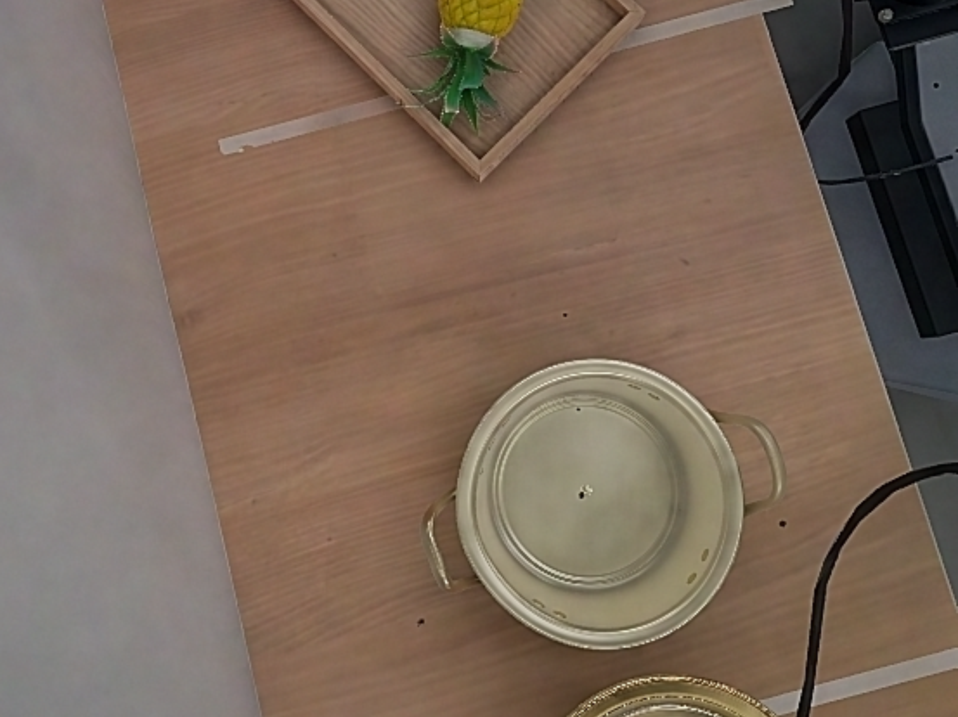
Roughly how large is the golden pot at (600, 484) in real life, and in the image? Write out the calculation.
Real span ≈ 16.6 cm
Edges: (469, 442), (731, 567)
Span in pixels = sqrt((731 - 469)^2 + (567 - 442)^2) = 290 px
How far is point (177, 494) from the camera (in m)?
0.609
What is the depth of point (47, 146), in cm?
54.3
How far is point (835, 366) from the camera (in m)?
0.680
